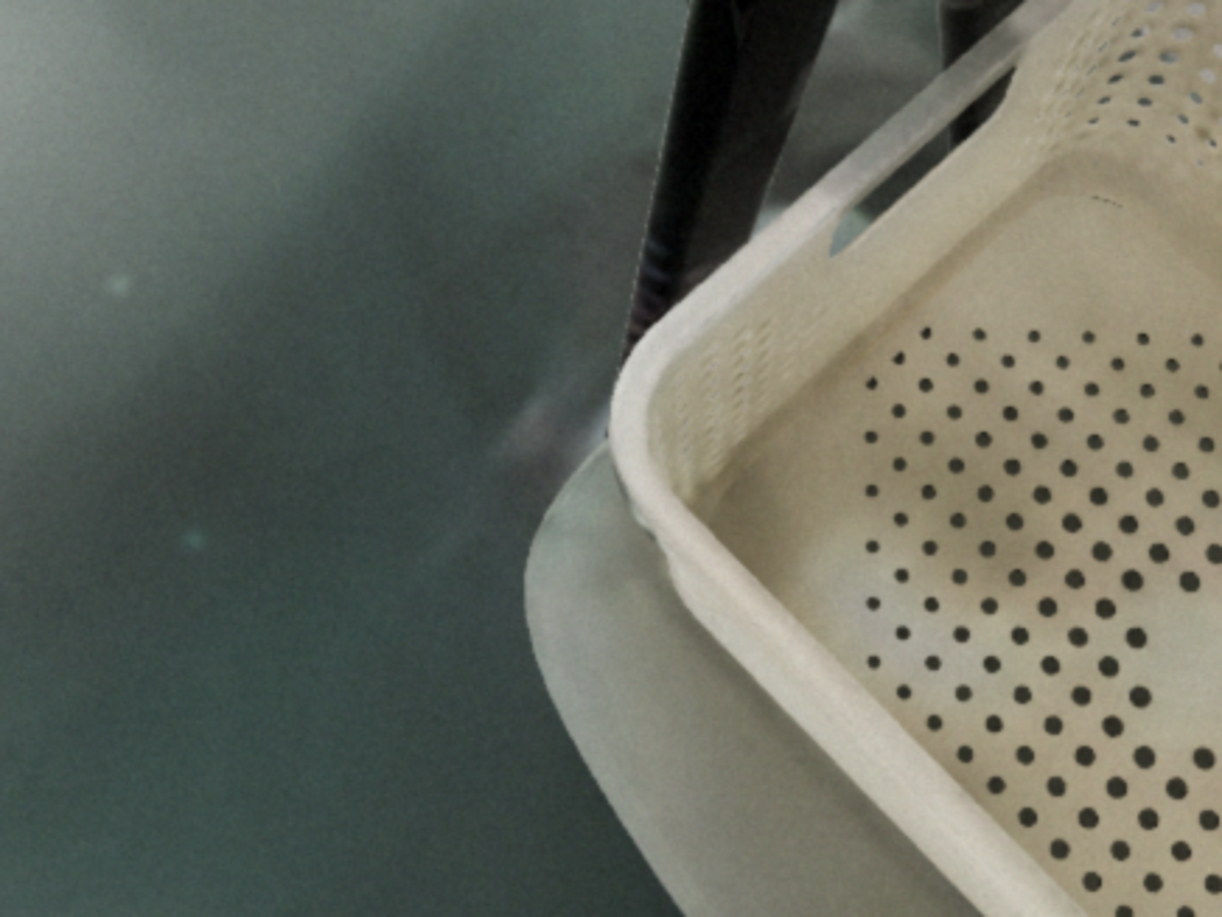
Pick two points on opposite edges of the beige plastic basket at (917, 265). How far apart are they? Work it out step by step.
Real size ≈ 23.5 cm
Edges: (963, 56), (971, 902)
Size in the image = √((971 - 963)² + (902 - 56)²) = 846 px
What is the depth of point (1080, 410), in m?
0.48
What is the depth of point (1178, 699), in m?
0.45
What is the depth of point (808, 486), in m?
0.47
